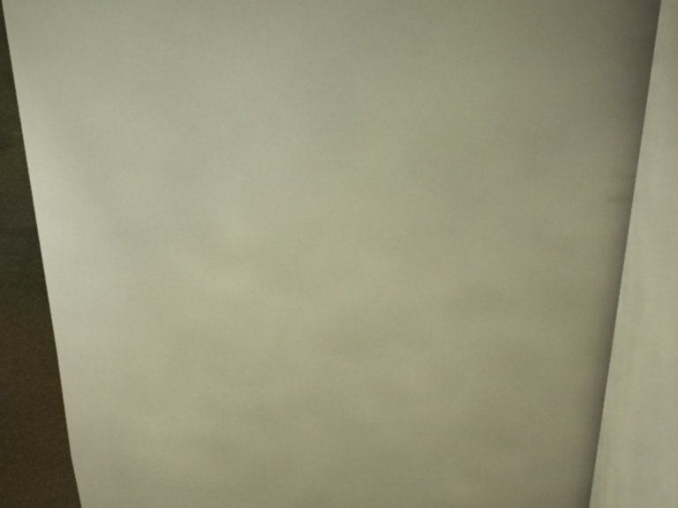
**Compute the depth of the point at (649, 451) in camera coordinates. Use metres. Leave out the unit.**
3.59

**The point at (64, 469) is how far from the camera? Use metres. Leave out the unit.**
5.13

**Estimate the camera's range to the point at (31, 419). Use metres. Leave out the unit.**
5.29

